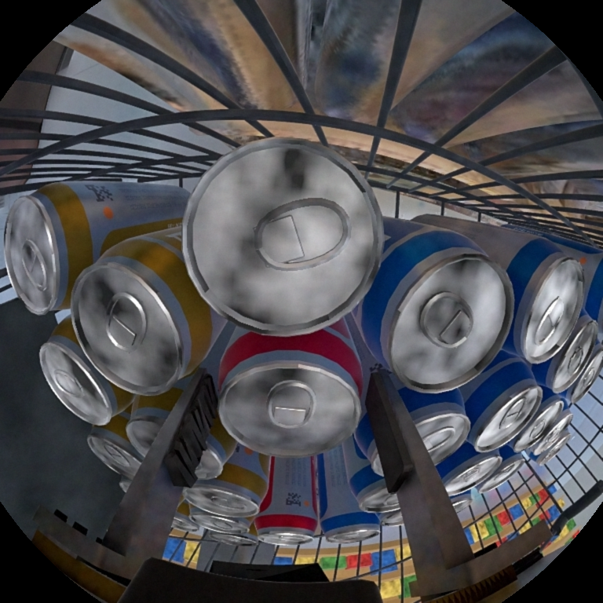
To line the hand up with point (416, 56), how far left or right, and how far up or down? right 5 centimetres, up 14 centimetres
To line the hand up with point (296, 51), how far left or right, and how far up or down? right 0 centimetres, up 16 centimetres
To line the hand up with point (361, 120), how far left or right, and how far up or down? right 5 centimetres, up 14 centimetres
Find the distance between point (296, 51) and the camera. 8 centimetres
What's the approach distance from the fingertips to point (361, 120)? 11 centimetres
